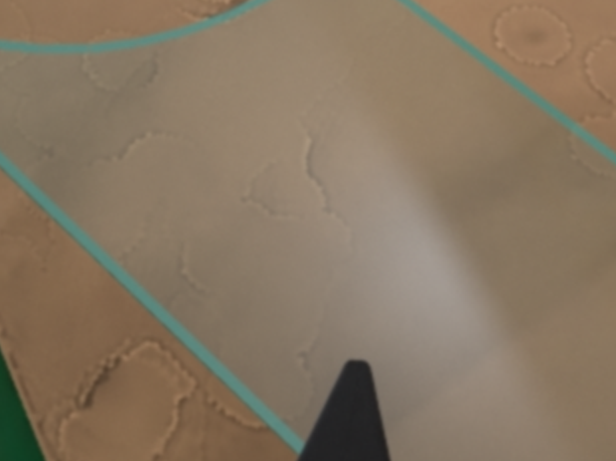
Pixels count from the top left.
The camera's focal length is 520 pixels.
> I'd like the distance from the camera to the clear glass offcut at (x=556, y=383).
Estimated at 11.4 cm.
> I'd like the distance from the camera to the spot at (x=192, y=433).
Estimated at 12.7 cm.
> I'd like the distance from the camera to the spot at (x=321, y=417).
Estimated at 9.5 cm.
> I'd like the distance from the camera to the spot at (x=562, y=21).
Estimated at 12.5 cm.
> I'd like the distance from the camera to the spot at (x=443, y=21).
Estimated at 12.9 cm.
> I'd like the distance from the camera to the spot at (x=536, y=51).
Estimated at 12.5 cm.
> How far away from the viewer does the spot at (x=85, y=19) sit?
It's 14.3 cm away.
